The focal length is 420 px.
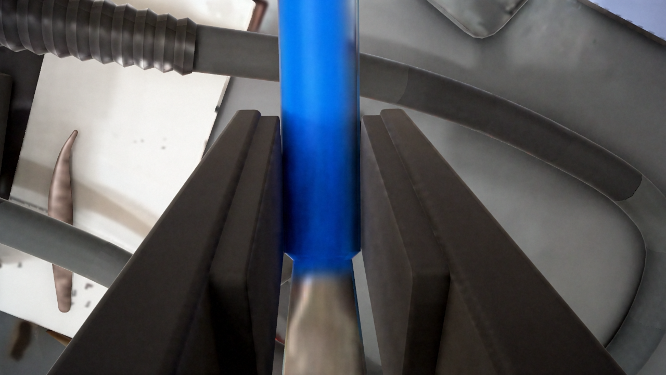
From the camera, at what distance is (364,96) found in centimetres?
15.7

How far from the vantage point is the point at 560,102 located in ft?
0.678

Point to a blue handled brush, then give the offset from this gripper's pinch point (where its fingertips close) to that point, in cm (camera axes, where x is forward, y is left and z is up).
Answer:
[318, 328], offset (-0.7, 0.0, -2.5)

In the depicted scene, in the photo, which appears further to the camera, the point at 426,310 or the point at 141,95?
the point at 141,95

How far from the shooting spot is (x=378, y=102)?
21.2 centimetres

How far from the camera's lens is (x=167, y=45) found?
0.403 feet

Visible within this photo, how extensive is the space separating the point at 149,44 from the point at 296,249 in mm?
87

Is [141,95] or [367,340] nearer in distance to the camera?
[141,95]

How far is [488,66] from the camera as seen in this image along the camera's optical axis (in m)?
0.205

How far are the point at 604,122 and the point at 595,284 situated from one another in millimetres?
86

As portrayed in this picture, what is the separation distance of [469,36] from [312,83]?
0.517ft

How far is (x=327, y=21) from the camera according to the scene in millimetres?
73

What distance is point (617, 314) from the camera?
9.05 inches

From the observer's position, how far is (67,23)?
11.4 cm

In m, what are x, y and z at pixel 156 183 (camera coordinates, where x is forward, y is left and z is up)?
(0.221, 0.092, 0.002)

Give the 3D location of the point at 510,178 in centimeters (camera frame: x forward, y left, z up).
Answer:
(21.7, -9.1, 0.5)

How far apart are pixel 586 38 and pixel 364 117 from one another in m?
0.184

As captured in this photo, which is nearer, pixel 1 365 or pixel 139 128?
pixel 139 128
